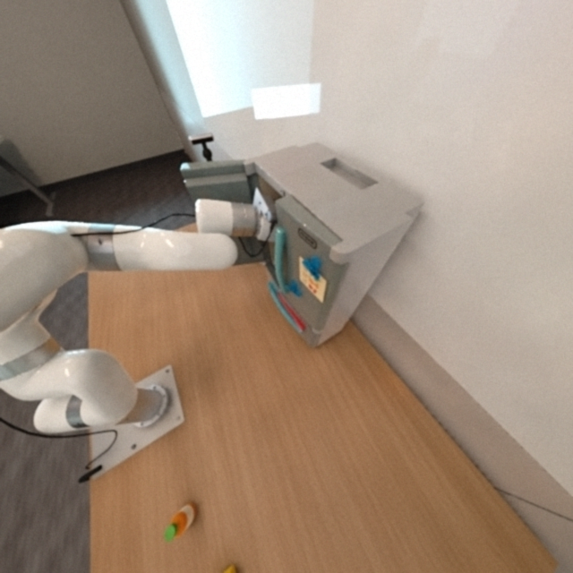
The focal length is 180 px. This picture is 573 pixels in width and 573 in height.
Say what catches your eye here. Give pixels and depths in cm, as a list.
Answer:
- cream shopping list paper (319, 288): 39.0 cm
- fridge (363, 209): 33.3 cm
- toy juice bottle (184, 522): 47.6 cm

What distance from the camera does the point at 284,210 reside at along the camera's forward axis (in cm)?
34.8

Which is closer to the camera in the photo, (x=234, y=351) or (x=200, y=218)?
(x=200, y=218)

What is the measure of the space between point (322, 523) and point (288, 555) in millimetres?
110

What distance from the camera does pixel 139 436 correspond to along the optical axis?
24.48 inches

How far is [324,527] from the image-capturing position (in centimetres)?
50.4

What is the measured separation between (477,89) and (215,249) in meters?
0.466

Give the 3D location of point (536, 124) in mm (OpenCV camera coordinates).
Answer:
(306, -199, 223)

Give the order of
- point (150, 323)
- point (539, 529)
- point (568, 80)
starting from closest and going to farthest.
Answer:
point (568, 80) → point (539, 529) → point (150, 323)

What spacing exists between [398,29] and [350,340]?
2.644 feet

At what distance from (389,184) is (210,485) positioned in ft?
3.095

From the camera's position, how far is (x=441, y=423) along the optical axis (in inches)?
25.10

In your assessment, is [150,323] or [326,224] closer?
[326,224]

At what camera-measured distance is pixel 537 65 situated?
207mm

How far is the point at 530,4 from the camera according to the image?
19.5cm

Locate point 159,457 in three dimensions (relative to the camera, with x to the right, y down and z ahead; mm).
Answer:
(-413, 556, 595)

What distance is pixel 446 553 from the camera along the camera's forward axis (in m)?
0.473

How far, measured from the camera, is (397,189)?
1.191ft
